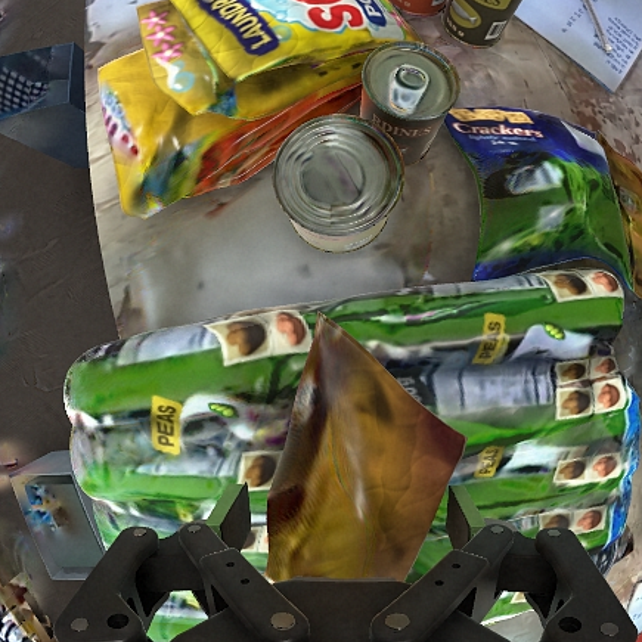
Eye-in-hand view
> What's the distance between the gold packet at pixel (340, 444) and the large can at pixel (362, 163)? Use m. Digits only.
0.151
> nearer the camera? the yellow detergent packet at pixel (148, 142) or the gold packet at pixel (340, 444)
gold packet
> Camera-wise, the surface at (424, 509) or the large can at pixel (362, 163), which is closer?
surface at (424, 509)
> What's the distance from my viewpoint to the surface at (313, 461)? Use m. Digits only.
0.141
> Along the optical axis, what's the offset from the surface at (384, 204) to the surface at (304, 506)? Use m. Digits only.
-0.074
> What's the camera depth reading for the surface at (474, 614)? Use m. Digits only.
0.091
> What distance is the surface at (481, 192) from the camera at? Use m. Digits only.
0.233
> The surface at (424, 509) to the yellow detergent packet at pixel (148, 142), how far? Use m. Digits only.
0.253
